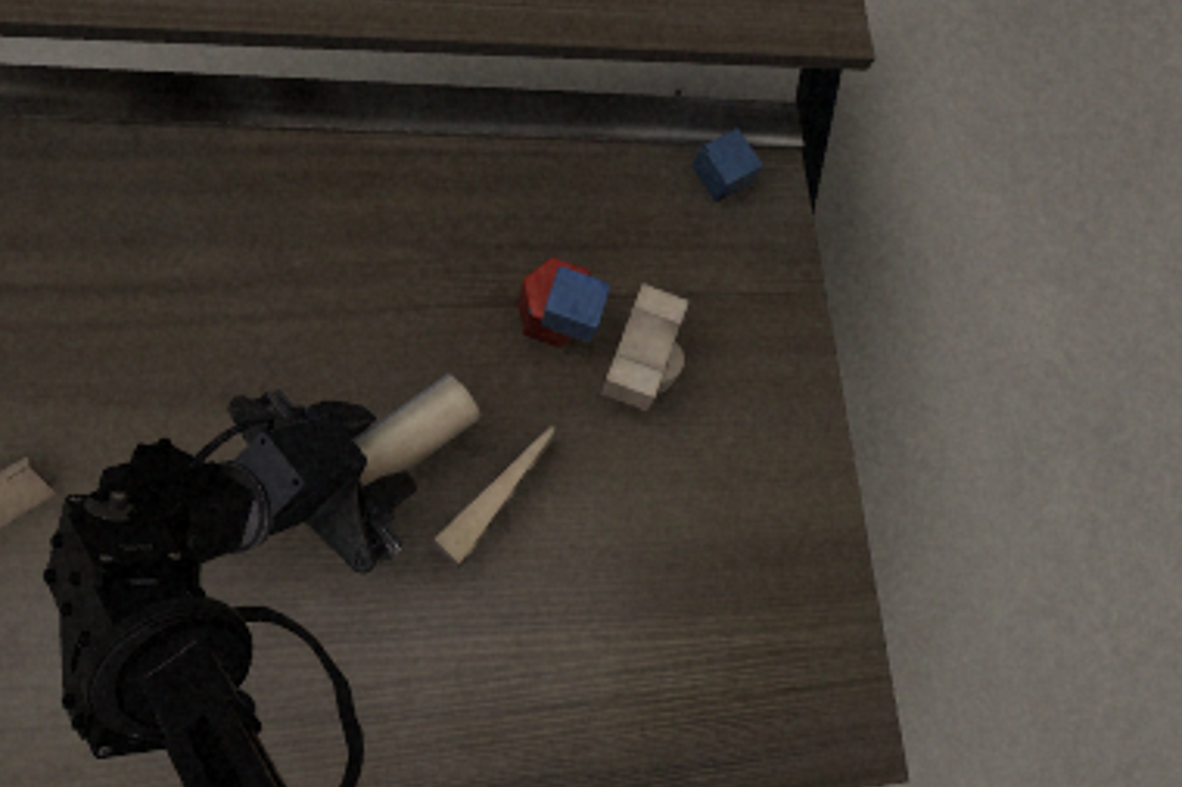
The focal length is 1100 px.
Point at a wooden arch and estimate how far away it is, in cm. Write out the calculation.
Location: (654, 349)
Edges: (625, 402), (665, 292)
Size in the image = √((665 - 625)² + (402 - 292)²) = 117 px
True size ≈ 6.6 cm
Distance = focal length × true size / size in the image = 1100 × 6.6 / 117 = 62.1 cm
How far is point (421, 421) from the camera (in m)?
0.562
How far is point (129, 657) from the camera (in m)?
0.340
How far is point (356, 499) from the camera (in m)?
0.501
